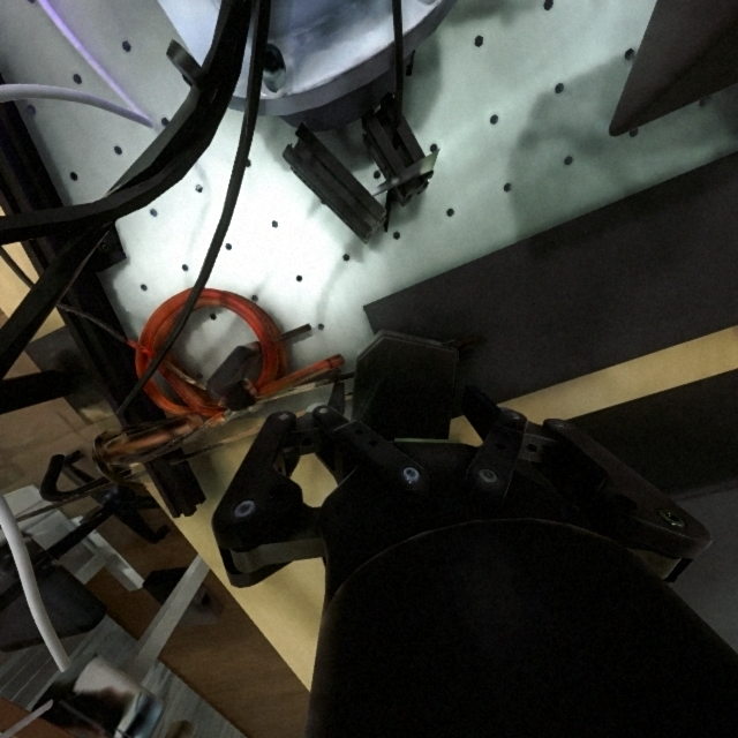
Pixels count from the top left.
line length the orange cord near column 227, row 301 to the point at column 589, row 596 (centimetres): 20
foreground pick, the point at column 589, row 596 vs the orange cord near column 227, row 301: point at column 589, row 596
farther from camera (the point at column 78, row 631 vs the point at column 403, row 37): point at column 78, row 631
the point at column 407, row 6 compared to the point at column 166, row 285, nearer: point at column 407, row 6
the point at column 527, row 488 depth from viewpoint (centimetres): 8
the point at column 438, row 488 z distance from camera (centimetres): 7
